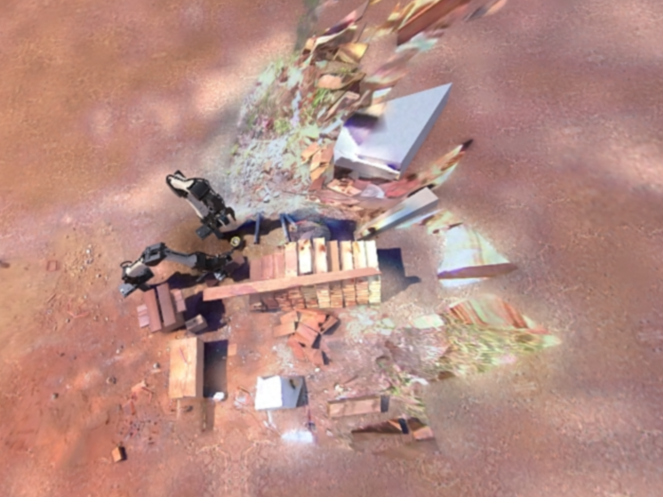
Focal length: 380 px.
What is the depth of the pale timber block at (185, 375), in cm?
199.3
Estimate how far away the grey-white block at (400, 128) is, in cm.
249.0
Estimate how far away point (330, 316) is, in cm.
217.3
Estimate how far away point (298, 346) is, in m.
2.143
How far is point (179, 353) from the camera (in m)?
2.085
